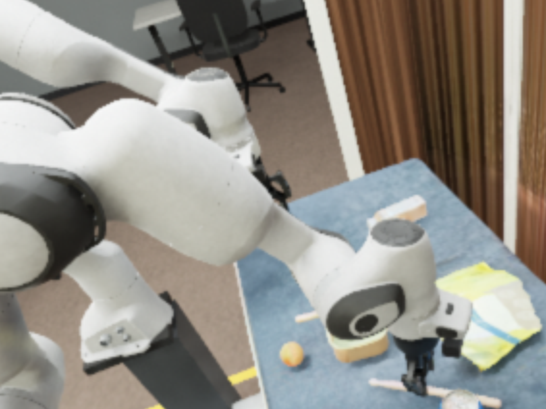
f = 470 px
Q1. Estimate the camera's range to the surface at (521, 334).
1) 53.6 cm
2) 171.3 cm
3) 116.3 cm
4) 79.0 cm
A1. 4

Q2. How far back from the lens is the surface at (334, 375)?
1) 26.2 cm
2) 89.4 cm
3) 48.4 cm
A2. 2

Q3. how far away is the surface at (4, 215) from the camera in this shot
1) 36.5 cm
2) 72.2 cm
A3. 1

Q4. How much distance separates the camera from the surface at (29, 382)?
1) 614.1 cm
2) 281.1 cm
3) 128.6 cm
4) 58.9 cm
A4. 4

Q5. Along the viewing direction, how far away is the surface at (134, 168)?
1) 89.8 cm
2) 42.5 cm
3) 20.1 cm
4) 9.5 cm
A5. 2

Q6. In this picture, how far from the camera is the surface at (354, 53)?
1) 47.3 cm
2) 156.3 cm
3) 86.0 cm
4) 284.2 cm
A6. 2

